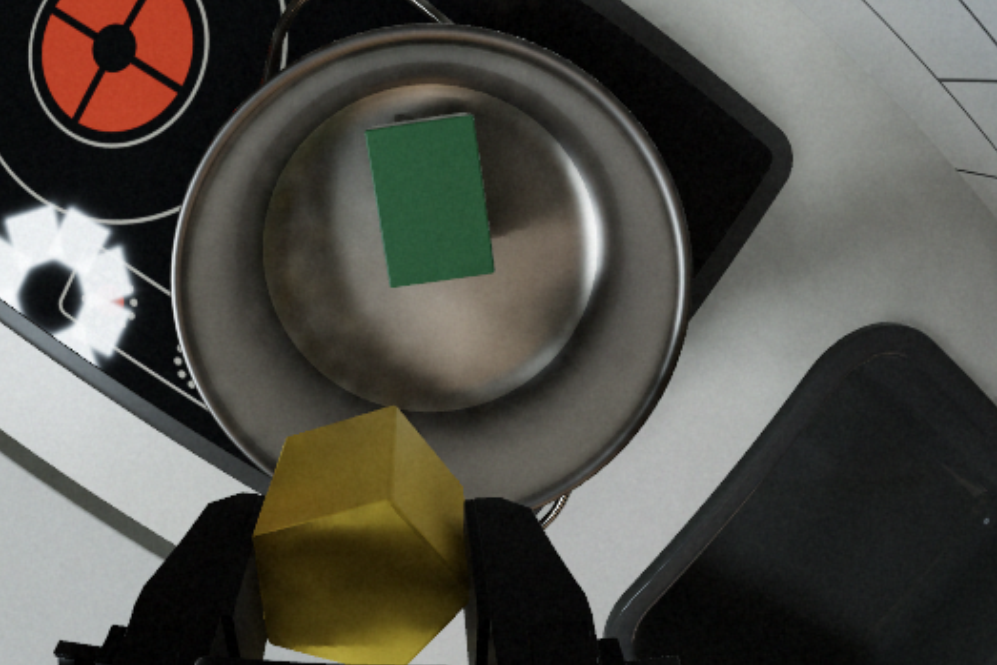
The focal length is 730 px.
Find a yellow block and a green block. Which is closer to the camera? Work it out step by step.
Yellow block: at (374, 593), depth ≈ 11.8 cm
Green block: at (414, 223), depth ≈ 17.0 cm
Compare the depths: 11.8 < 17.0
Closer: yellow block
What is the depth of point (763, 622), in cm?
32.1
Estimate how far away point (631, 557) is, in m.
0.245
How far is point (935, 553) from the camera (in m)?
0.320
